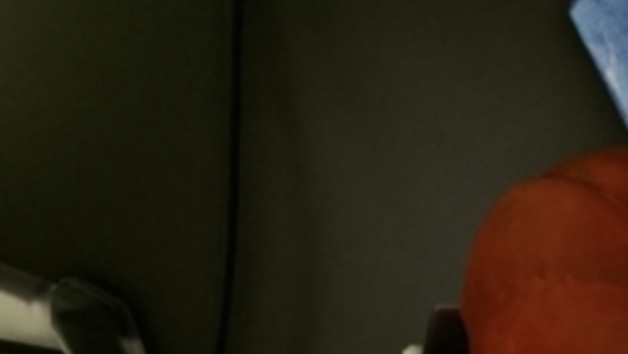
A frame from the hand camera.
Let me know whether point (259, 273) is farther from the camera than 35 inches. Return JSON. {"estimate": false}
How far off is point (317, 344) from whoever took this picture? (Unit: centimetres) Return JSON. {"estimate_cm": 52.1}
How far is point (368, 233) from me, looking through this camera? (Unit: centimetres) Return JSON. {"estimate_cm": 50.2}
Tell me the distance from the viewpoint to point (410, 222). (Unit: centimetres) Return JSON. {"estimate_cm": 49.8}
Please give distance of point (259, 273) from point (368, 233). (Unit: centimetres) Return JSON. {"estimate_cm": 5.4}
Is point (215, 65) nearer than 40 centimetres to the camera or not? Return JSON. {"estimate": false}
